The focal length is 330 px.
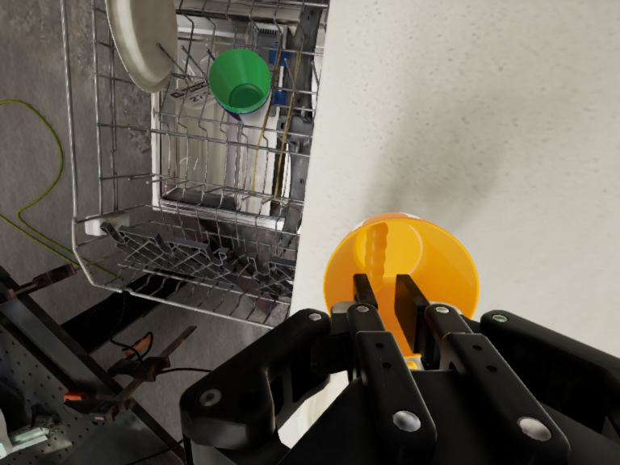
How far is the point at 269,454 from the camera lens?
75 millimetres

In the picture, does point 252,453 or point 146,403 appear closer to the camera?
point 252,453

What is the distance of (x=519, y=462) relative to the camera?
0.064 meters

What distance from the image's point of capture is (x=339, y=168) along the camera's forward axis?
0.771 ft

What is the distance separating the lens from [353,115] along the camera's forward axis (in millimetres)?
224

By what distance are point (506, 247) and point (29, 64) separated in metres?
1.626

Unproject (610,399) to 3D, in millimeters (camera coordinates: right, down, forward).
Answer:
(77, 43, 84)

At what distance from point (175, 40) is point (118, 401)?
0.548 m

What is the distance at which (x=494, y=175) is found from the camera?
0.219 metres

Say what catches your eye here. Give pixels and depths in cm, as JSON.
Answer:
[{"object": "dishwasher rack", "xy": [295, 118], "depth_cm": 50.6}]

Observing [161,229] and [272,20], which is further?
[161,229]

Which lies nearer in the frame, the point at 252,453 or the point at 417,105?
the point at 252,453

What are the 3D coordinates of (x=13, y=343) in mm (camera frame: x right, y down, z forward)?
(-467, 175, 517)

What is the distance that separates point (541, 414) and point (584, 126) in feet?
0.684

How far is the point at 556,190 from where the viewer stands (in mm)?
215

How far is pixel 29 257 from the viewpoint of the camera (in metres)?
1.419

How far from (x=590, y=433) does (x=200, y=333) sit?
1445 mm

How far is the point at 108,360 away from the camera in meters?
1.495
